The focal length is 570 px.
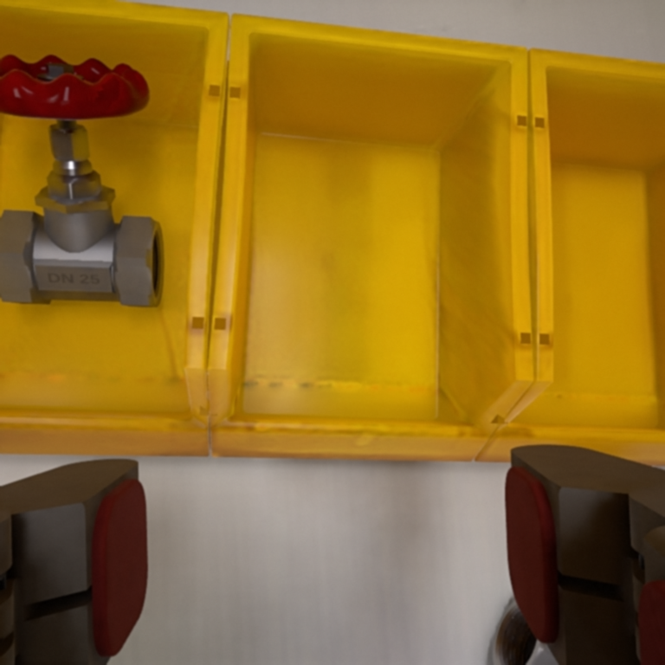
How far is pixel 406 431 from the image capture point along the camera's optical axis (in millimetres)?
247

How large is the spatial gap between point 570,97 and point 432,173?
0.246ft

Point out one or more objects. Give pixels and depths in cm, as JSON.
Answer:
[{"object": "yellow bin", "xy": [321, 186], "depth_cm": 29.6}, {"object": "gate valve", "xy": [31, 271], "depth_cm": 23.3}]

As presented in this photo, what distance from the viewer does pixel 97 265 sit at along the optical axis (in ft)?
0.78

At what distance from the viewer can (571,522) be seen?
0.10m

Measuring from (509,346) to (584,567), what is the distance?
0.13 metres

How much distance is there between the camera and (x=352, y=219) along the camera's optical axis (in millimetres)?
296

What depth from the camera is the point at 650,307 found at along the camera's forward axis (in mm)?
315

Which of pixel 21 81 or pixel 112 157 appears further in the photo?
pixel 112 157

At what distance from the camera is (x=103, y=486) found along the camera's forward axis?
0.381 feet

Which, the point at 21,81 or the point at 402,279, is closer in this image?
the point at 21,81

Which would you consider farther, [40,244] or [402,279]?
[402,279]

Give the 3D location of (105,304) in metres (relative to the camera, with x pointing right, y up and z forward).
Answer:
(-0.108, 0.013, 0.273)

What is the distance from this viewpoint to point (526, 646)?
0.28 metres

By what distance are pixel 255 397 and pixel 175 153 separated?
127mm

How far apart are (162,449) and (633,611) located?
19.5 cm

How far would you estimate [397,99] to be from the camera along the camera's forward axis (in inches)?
10.30

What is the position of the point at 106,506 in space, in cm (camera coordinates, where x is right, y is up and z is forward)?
(-4.4, -3.4, 11.1)
